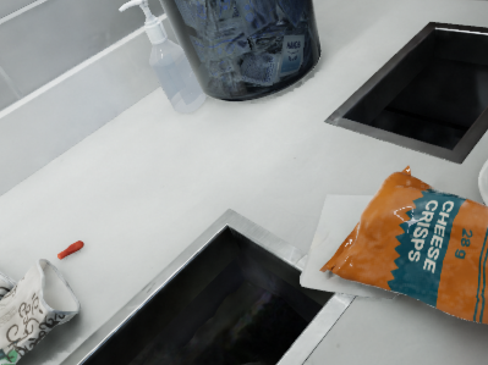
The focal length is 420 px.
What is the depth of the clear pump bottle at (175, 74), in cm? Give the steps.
Physical size ≈ 11.6 cm
Edges: (158, 40), (193, 110)
Size in pixels = √((193 - 158)² + (110 - 40)²) = 78 px
Depth = focal length · physical size / size in pixels = 420 · 11.6 / 78 = 62.5 cm
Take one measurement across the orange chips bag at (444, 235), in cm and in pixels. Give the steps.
Physical size ≈ 8.7 cm
Edges: (422, 301), (458, 195)
Size in pixels = √((458 - 422)² + (301 - 195)²) = 112 px
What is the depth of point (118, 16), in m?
0.68
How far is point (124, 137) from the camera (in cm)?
66.4
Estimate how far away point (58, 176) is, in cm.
63.1
